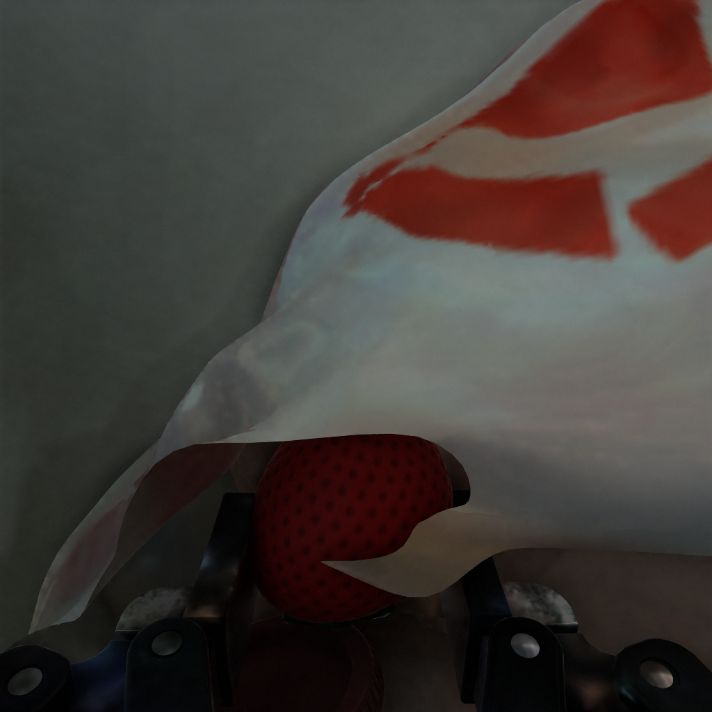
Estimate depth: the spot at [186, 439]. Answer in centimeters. About 14.8 centimeters
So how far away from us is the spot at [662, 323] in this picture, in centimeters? About 10.3 centimeters
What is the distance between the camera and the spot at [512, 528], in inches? About 4.2 inches
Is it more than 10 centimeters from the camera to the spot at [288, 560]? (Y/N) Y
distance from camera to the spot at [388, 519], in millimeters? About 123 millimeters
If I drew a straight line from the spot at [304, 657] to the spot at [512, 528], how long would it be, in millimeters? About 73 millimeters
